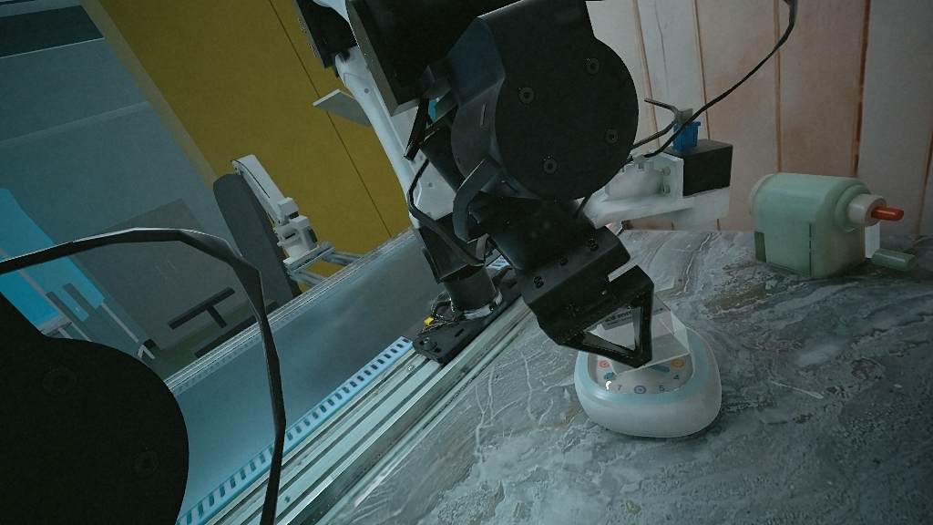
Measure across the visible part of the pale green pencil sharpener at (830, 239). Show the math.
True size ≈ 9.0 cm
Edge pixels: (828, 278), (836, 176)
Apparent size = sqrt((836 - 828)^2 + (278 - 176)^2) = 102 px
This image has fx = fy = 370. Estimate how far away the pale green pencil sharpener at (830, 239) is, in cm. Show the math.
Distance = focal length * true size / apparent size = 370 * 9.0 / 102 = 32.6 cm
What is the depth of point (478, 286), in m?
0.463
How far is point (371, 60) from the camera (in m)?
0.196
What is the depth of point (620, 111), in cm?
13.7
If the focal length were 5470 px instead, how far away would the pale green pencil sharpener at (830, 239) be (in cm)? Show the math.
Distance = focal length * true size / apparent size = 5470 * 9.0 / 102 = 482.6 cm
